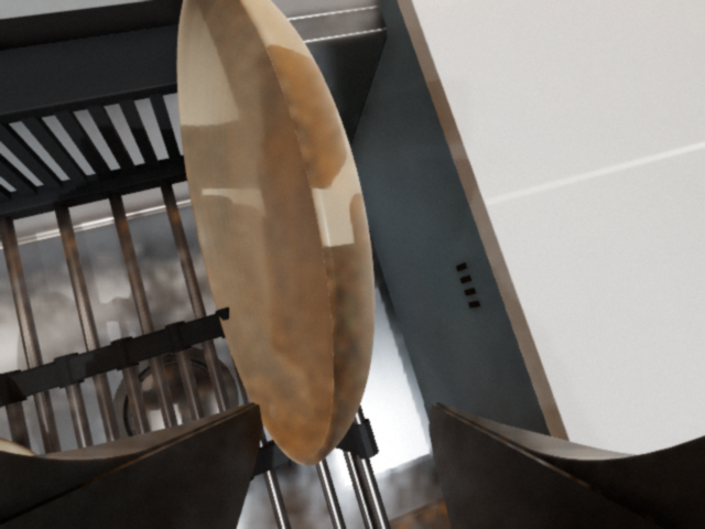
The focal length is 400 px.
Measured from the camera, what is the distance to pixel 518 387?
219 millimetres

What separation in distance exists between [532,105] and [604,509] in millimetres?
217

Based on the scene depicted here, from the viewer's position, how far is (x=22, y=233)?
37.1 centimetres

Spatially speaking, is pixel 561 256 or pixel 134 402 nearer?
pixel 561 256

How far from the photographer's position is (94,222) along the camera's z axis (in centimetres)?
38.5

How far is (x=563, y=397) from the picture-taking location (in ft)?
0.613

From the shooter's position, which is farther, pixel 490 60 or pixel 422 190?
pixel 422 190

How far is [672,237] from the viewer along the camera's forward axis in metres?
0.212

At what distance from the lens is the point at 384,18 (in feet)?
0.835

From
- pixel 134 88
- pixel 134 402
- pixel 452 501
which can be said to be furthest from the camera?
pixel 134 402

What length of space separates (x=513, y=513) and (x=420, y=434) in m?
0.364

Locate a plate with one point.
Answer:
(256, 263)

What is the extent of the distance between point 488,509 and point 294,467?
0.346 m

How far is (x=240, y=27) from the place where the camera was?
6.05 inches

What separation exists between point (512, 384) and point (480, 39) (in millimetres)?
192

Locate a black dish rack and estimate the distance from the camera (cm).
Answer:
(62, 93), 20.9 cm

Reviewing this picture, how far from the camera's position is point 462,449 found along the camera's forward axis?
0.290ft

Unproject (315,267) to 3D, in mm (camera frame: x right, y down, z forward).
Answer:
(-15, 1, 156)

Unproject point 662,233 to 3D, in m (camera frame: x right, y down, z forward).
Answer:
(0.166, -0.017, 0.212)
